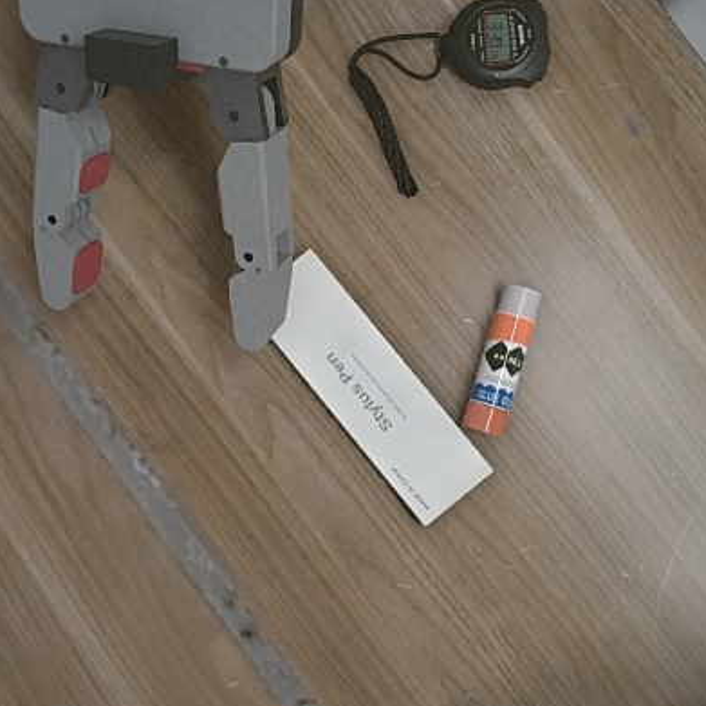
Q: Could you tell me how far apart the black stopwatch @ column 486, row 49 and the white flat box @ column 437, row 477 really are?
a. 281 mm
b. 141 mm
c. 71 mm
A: a. 281 mm
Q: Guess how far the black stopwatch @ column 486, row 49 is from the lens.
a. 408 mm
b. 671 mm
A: b. 671 mm
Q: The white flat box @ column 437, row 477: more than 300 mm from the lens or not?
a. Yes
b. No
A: a. Yes
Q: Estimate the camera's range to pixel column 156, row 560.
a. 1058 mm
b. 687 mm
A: b. 687 mm
